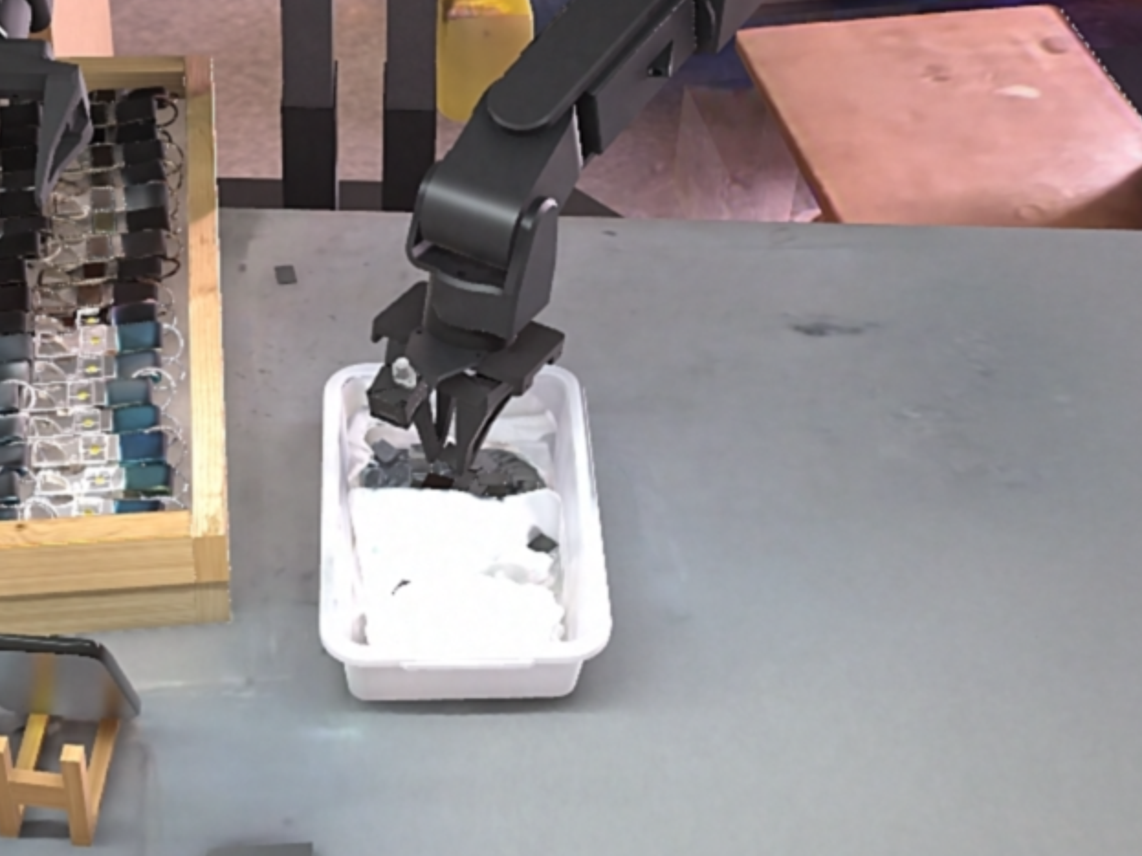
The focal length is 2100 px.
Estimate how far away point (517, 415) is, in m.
1.361
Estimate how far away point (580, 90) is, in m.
1.222
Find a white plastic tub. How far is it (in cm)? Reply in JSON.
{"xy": [492, 668], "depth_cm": 117.0}
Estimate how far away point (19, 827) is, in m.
1.127
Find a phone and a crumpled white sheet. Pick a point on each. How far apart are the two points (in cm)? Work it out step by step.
Phone: at (70, 668), depth ≈ 105.9 cm
Crumpled white sheet: at (448, 548), depth ≈ 129.6 cm
Difference in the image plane ≈ 17.4 cm
Depth difference = 129.6 - 105.9 = 23.7 cm
Total distance = sqrt(difference in the image plane^2 + depth difference^2) = sqrt(17.4^2 + 23.7^2) = 29.4 cm
